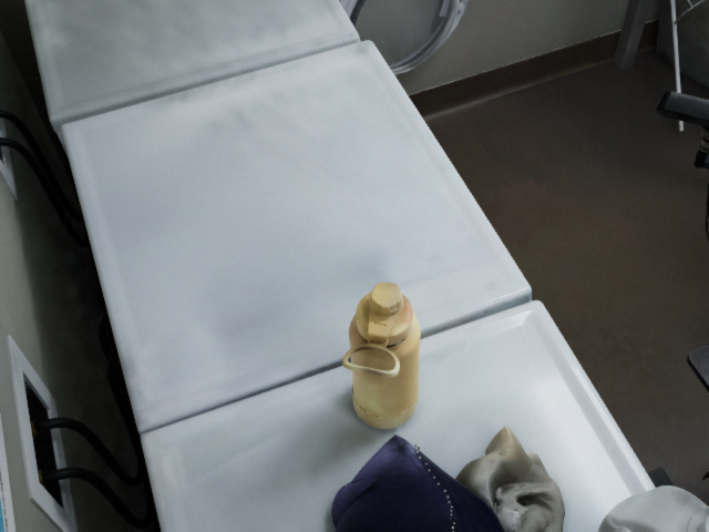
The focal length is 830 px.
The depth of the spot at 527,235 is 9.2 feet.
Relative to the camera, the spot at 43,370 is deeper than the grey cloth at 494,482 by 1.2 feet.
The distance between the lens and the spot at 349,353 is 3.2 feet.
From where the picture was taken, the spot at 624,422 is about 7.8 feet away.
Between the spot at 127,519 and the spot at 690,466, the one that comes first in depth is the spot at 127,519.
